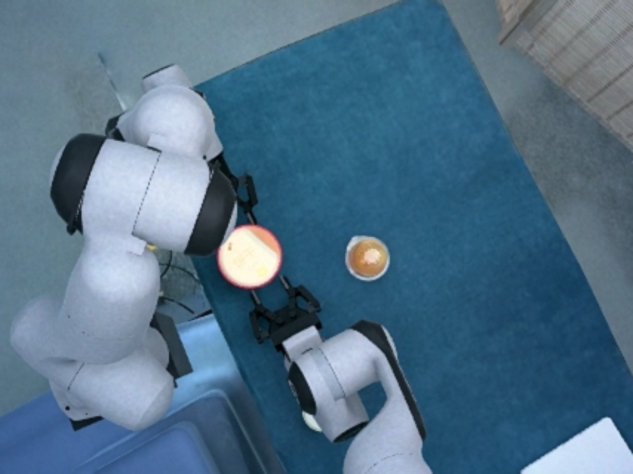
Tell me how far into the scene the small orange snack cup @ <368, 261> sits, measured from the camera. Give it in feet. 4.7 feet
Pixel <126, 411> and pixel <443, 397>: which one is nearer to the camera? pixel <126, 411>
Depth-wise, pixel <598, 387> or pixel <300, 320>: which comes first? pixel <300, 320>
How much distance lies between the small orange snack cup @ <368, 261> and pixel <598, 387>, point to point? Give it in feet. 1.8 feet
Would you say pixel <451, 271> sits under 2 feet away from the camera? no
Depth to pixel <445, 128>, please. Give it in feet. 5.0 feet
Looking at this photo, what's the depth of pixel <473, 211>? Give it in feet. 5.0 feet
how far away is pixel <451, 271> from pixel <443, 397>
Give it in feet. 0.8 feet
